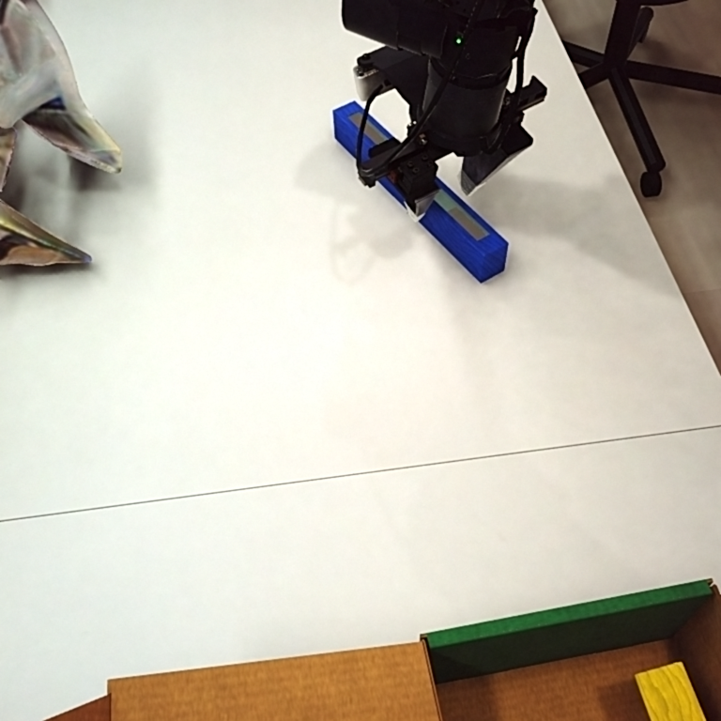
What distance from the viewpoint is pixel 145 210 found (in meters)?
0.732

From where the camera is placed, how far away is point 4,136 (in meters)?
0.651

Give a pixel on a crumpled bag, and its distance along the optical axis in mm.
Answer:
(22, 240), 657 mm

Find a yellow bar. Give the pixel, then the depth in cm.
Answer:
(666, 682), 41.8 cm

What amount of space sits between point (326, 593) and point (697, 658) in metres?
0.227

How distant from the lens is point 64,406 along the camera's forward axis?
61.1 cm

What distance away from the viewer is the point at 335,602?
51.4 centimetres

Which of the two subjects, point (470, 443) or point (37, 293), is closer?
point (470, 443)

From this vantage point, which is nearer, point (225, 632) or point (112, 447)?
point (225, 632)

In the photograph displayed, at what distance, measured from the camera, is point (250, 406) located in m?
0.604

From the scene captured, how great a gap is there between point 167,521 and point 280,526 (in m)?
0.079

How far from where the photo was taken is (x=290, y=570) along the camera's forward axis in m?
0.528

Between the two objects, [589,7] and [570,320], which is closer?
[570,320]

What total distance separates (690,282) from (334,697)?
1.446m

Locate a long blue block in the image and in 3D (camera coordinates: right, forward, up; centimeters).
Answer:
(462, 237), at (8.4, 65.1, 10.1)

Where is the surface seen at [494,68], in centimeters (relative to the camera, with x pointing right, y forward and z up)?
(8.8, 52.0, 19.2)

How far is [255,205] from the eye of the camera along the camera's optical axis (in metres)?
0.731

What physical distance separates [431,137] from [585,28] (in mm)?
1818

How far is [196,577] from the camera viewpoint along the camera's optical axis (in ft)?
1.731

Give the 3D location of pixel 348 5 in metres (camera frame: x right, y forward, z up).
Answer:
(-0.008, 0.516, 0.231)
